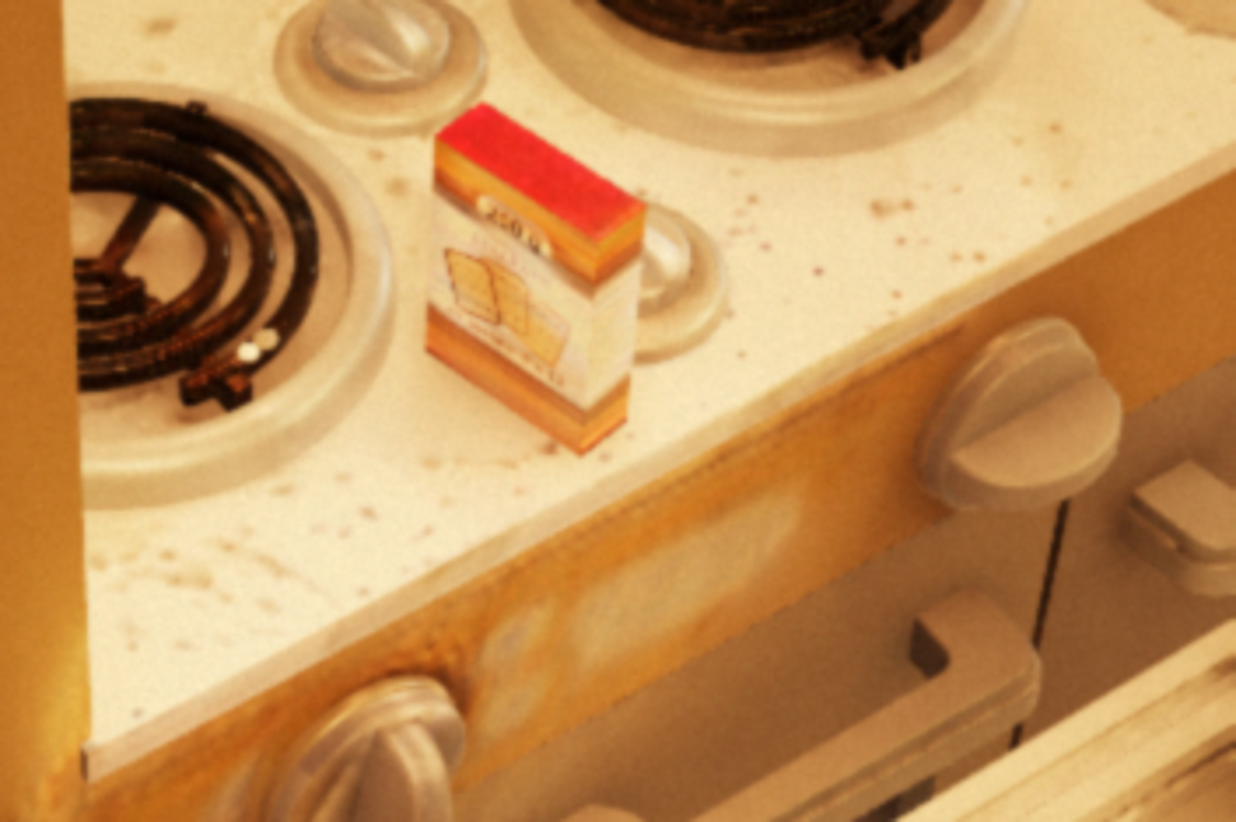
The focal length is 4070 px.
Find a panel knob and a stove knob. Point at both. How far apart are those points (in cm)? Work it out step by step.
Panel knob: at (362, 816), depth ≈ 93.9 cm
Stove knob: at (358, 50), depth ≈ 102.0 cm
Gap in the image plane ≈ 17.9 cm
Depth gap = 102.0 - 93.9 = 8.1 cm
Distance = √(gap in the image plane² + depth gap²) = √(17.9² + 8.1²) = 19.6 cm
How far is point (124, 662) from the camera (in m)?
0.893
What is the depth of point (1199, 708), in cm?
80.8
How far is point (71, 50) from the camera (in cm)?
104.0
